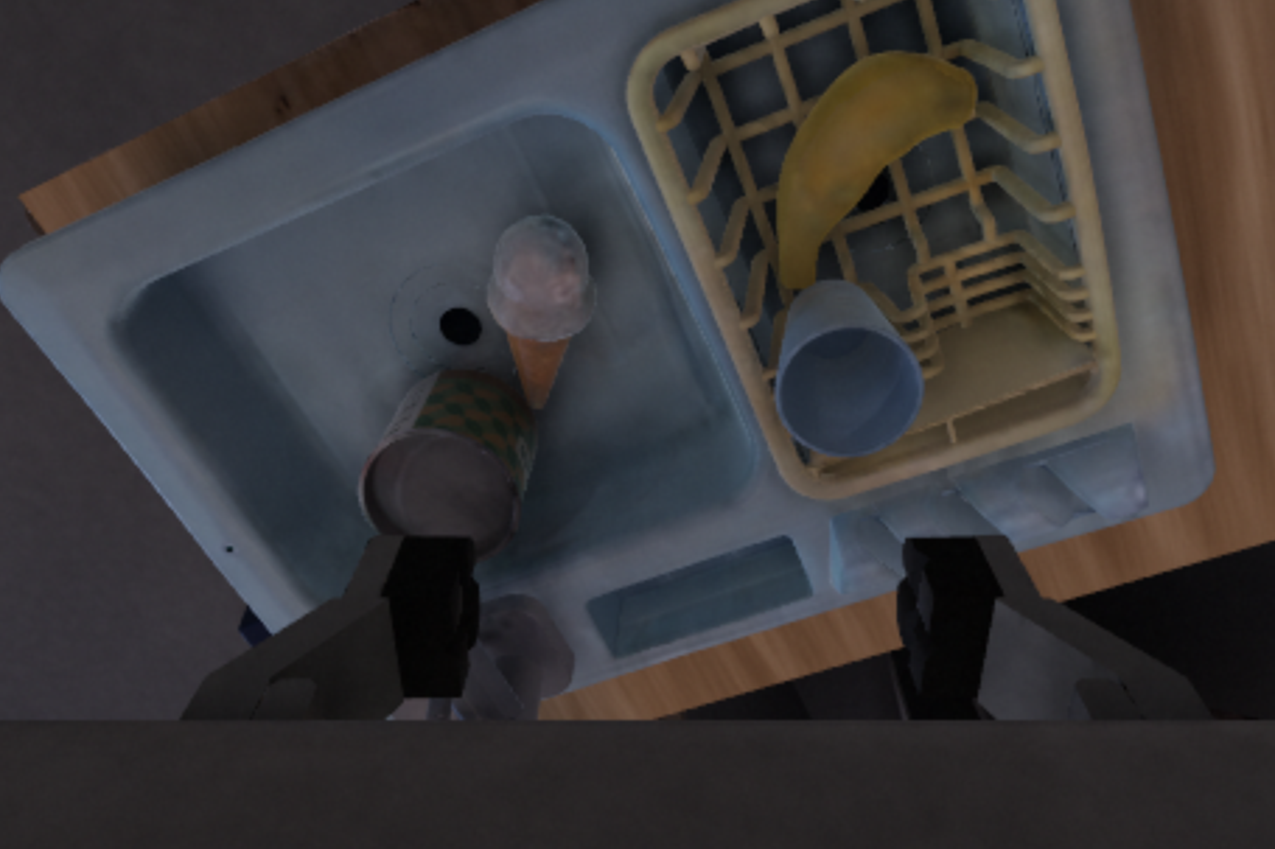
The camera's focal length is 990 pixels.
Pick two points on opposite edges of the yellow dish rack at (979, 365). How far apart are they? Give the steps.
Physical size ~ 13.1 cm
Opposite edges: (703, 293), (1084, 136)
Apparent size = sqrt((1084 - 703)**2 + (293 - 136)**2) = 412 px
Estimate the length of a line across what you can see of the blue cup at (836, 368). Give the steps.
Physical size ~ 4.6 cm
Opposite edges: (779, 368), (921, 368)
Apparent size = 921 - 779 = 142 px
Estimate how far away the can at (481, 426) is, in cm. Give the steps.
Physical size ~ 5.9 cm
Opposite edges: (406, 396), (536, 448)
Apparent size = sqrt((536 - 406)**2 + (448 - 396)**2) = 140 px
Depth = focal length * physical size / apparent size = 990 * 5.9 / 140 = 41.7 cm
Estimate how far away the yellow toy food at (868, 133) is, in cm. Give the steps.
Physical size ~ 8.1 cm
Opposite edges: (776, 231), (940, 59)
Apparent size = sqrt((940 - 776)**2 + (231 - 59)**2) = 238 px
Depth = focal length * physical size / apparent size = 990 * 8.1 / 238 = 33.7 cm
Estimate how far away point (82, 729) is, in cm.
10.0
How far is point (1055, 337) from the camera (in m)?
0.370
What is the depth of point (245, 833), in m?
0.087
